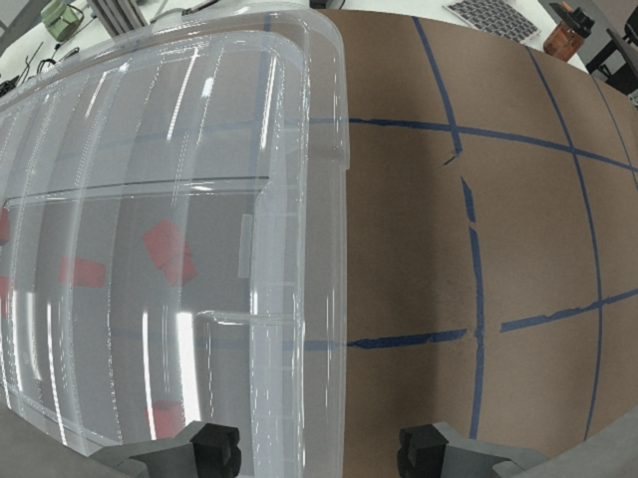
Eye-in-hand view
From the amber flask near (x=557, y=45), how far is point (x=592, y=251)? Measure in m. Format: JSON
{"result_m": 0.549}

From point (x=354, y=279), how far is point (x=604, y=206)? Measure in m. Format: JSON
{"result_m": 0.439}

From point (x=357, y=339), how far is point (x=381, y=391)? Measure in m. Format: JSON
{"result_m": 0.061}

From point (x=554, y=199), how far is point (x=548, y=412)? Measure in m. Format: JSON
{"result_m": 0.287}

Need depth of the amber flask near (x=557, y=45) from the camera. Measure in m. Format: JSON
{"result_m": 0.400}

